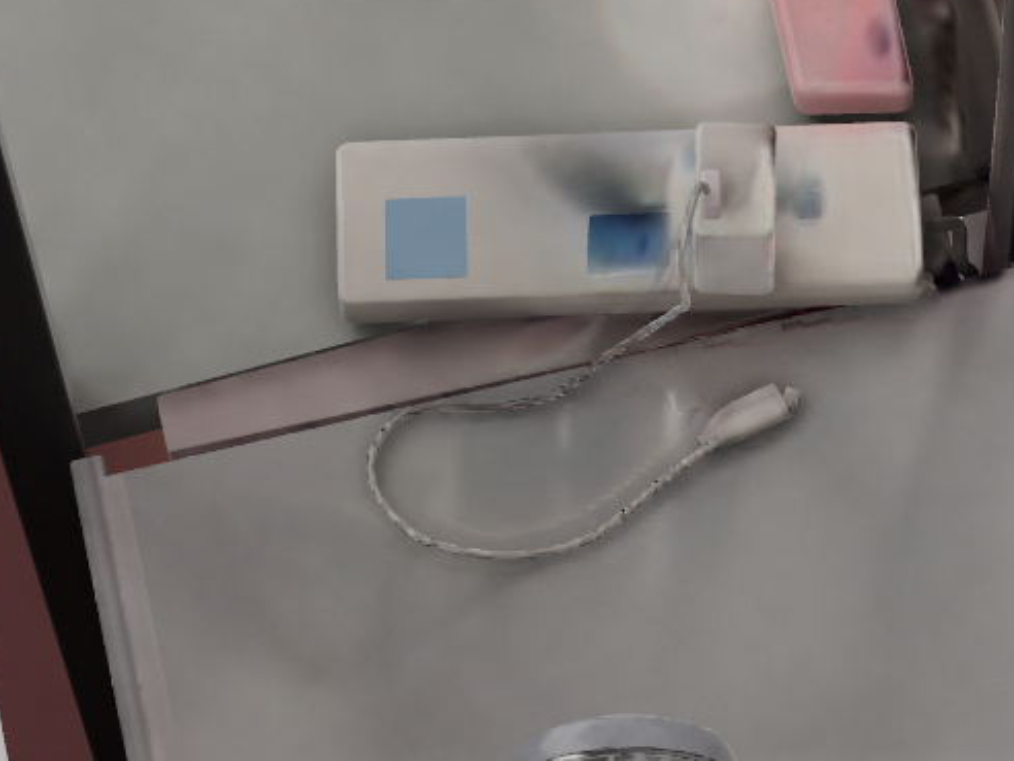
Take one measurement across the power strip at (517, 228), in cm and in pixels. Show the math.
True size ≈ 6.8 cm
Endpoints: (514, 136), (521, 317)
Apparent size = √((521 - 514)² + (317 - 136)²) = 181 px
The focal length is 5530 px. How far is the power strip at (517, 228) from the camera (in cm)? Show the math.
Depth = focal length × true size / apparent size = 5530 × 6.8 / 181 = 207.8 cm
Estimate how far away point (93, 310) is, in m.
2.06
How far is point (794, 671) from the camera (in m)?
1.99
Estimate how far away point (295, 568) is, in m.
2.02
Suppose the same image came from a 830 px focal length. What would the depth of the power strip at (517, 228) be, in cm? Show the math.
Depth = focal length × true size / apparent size = 830 × 6.8 / 181 = 31.2 cm
